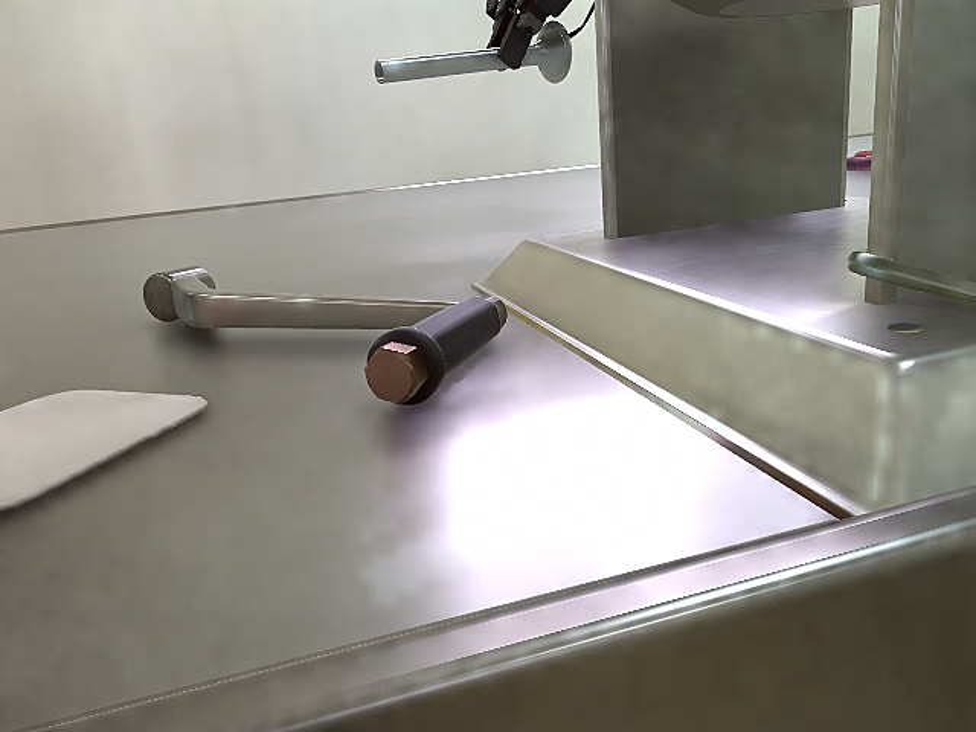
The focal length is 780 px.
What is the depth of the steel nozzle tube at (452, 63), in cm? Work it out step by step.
Actual size ≈ 10.4 cm
Edges: (375, 72), (498, 59)
Size in pixels = √((498 − 375)² + (72 − 59)²) = 124 px
Depth = focal length × actual size ÷ size in pixels = 780 × 10.4 ÷ 124 = 65.4 cm
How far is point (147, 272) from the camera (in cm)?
58.3
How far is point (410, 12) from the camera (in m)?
1.859
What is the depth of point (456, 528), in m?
0.169
